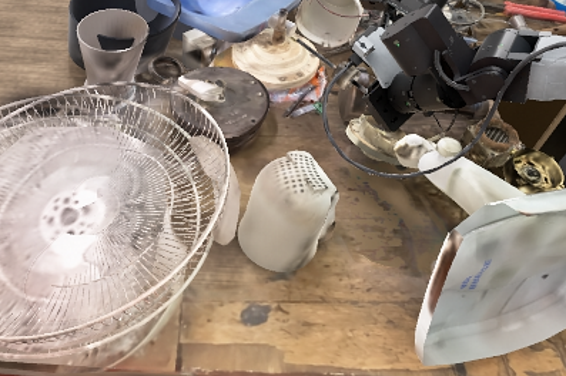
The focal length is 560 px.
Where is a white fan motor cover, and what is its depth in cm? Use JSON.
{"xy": [295, 200], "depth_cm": 73.5}
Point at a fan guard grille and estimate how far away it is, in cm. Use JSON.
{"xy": [107, 201], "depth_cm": 83.1}
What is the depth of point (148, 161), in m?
0.873
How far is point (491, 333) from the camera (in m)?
0.758
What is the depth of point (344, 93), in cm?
103.8
